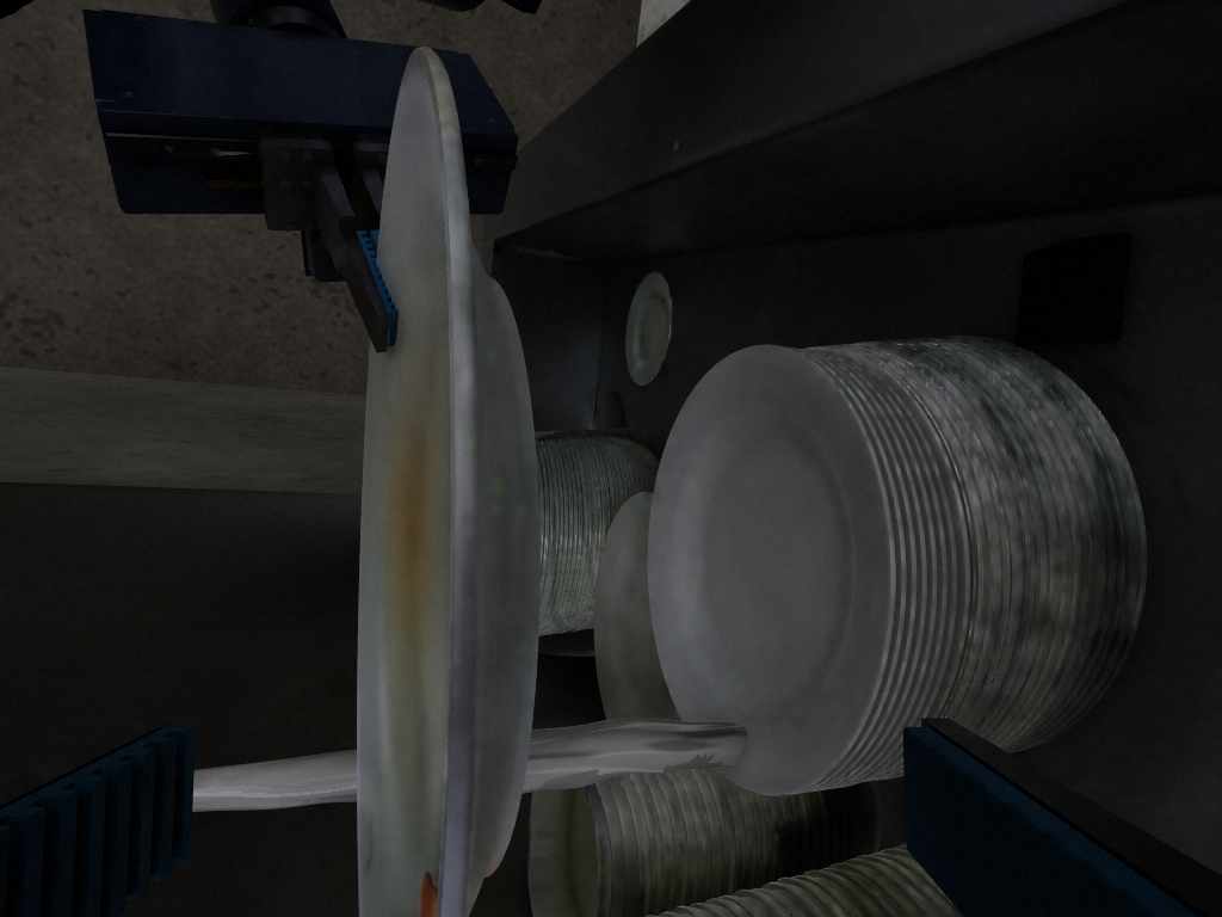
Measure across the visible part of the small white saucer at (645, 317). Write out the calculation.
Physical span ≈ 14.6 cm
Opposite edges: (649, 272), (649, 383)
Span in pixels = 383 − 272 = 111 px
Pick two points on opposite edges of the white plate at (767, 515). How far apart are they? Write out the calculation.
Physical span ≈ 23.9 cm
Opposite edges: (759, 345), (783, 794)
Span in pixels = √((783 − 759)² + (794 − 345)²) = 450 px
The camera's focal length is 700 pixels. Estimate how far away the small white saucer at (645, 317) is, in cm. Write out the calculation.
Distance = focal length × physical span / span in pixels = 700 × 14.6 / 111 = 92.1 cm
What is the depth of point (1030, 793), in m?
0.07
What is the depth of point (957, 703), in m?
0.32
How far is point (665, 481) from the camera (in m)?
0.51
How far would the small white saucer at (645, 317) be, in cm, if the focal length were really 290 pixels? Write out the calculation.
Distance = focal length × physical span / span in pixels = 290 × 14.6 / 111 = 38.1 cm
